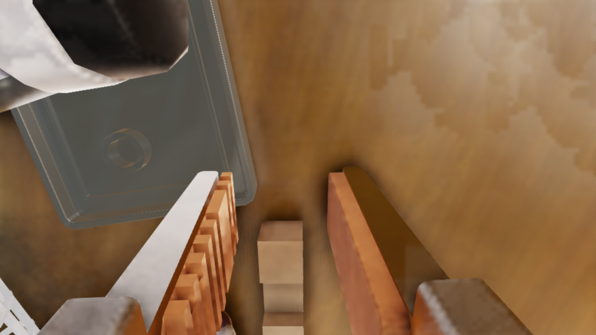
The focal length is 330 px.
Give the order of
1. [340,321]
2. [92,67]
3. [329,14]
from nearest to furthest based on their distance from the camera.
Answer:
[92,67] → [329,14] → [340,321]

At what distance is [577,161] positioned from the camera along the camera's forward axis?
70 millimetres

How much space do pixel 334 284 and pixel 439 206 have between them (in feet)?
0.10

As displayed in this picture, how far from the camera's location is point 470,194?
0.239 ft

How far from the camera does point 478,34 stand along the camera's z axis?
62mm

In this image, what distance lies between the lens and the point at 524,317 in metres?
0.08

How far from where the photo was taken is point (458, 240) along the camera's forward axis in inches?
3.02

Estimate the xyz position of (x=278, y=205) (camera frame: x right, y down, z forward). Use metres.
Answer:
(-0.004, 0.009, 0.074)

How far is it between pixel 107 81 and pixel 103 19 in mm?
12

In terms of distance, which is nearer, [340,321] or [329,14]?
[329,14]

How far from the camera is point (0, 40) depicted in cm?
3.8

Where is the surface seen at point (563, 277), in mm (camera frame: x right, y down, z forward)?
(65, 27, 80)

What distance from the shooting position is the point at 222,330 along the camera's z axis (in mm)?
74

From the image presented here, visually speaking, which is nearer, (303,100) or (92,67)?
(92,67)

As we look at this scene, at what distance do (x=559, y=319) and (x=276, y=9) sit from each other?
0.10 metres

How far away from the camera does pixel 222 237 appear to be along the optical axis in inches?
2.10

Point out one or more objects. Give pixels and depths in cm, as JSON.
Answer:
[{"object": "notched wooden stick", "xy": [276, 248], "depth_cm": 6.7}]

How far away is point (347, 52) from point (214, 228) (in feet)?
0.14
